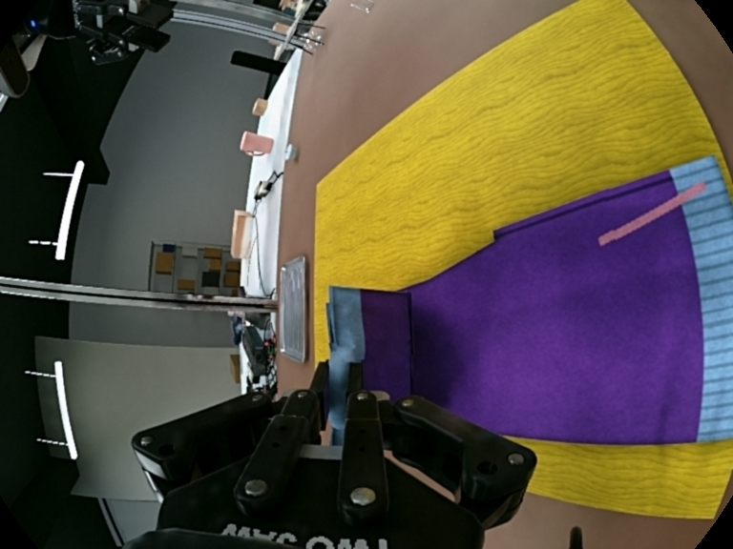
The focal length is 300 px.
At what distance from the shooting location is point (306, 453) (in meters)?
0.078

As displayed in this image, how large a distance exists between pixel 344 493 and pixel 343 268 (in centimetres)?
33.8

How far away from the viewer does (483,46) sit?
0.283 meters

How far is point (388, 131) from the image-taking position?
320 millimetres

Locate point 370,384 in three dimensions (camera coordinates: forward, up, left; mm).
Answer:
(178, -70, -3)

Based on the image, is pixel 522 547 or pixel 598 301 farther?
pixel 522 547

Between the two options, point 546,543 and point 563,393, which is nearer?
point 563,393

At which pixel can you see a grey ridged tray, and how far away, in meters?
(289, 312), 0.769 meters

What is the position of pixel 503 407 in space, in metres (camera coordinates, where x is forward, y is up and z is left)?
(0.172, -0.090, -0.093)

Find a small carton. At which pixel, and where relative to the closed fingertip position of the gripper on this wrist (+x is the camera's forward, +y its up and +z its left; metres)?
(243,218), offset (1.148, 0.324, 0.569)

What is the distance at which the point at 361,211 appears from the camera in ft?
1.177

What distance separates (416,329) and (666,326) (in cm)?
19.4

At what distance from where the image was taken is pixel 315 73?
0.817m

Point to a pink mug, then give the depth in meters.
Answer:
(265, 145), 1.149 meters

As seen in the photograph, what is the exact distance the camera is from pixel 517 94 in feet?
0.587

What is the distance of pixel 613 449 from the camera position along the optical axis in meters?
0.108

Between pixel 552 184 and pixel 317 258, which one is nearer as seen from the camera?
pixel 552 184

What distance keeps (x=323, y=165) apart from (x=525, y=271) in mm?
594

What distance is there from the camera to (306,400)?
0.106 metres

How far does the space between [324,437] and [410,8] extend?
910 millimetres
